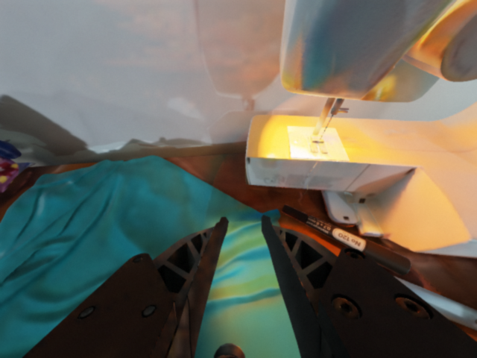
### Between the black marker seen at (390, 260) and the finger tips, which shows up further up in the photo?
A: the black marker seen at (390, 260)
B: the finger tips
B

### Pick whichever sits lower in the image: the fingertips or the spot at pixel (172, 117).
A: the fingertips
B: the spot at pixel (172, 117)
A

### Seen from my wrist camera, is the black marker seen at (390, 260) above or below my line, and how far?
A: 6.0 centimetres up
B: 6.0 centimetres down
B

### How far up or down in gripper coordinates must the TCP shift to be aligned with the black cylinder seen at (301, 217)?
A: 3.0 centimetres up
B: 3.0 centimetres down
B

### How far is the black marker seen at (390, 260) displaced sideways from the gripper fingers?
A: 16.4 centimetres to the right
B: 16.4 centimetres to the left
A

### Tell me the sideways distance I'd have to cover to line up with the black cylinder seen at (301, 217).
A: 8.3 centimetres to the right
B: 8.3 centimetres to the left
A

